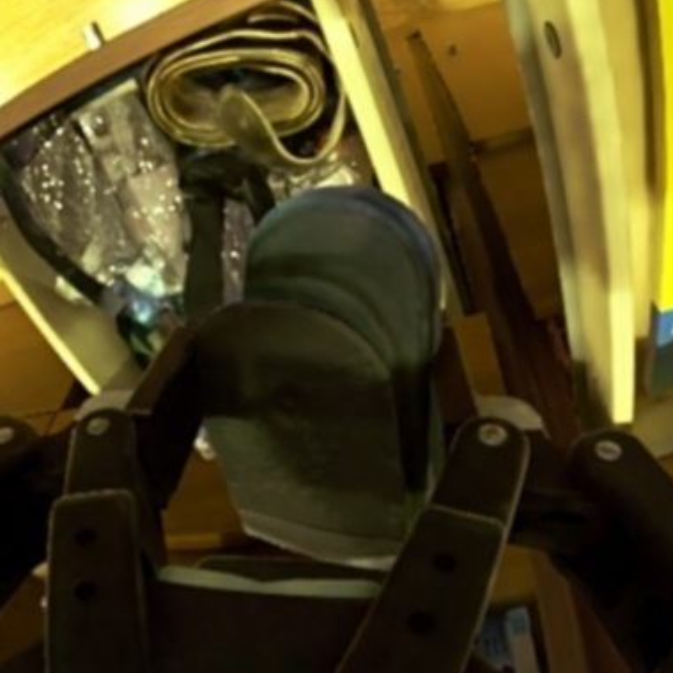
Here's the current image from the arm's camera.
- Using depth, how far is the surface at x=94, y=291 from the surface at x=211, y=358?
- 12.3 in
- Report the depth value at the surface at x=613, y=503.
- 2.8 in
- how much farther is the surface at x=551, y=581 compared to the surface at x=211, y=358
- 3.4 in
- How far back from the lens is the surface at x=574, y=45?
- 5.5 in
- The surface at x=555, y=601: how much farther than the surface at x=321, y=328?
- 3.7 in
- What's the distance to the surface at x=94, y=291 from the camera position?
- 15.3 in
